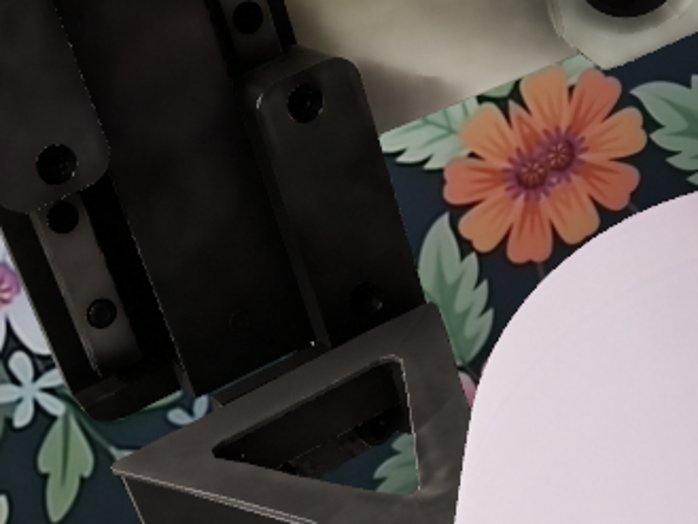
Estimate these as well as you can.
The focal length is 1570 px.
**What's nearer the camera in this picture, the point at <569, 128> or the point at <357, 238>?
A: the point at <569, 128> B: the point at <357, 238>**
B

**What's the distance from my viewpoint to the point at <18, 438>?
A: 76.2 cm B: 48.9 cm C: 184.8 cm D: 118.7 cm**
A

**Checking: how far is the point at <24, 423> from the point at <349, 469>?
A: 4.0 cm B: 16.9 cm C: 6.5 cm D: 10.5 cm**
B

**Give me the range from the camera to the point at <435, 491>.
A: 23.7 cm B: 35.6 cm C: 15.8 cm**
A

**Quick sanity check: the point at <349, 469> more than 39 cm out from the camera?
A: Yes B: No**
A

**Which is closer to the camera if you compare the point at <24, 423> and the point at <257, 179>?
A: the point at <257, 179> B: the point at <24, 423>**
A

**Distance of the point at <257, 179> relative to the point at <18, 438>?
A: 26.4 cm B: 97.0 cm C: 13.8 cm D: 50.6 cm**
D

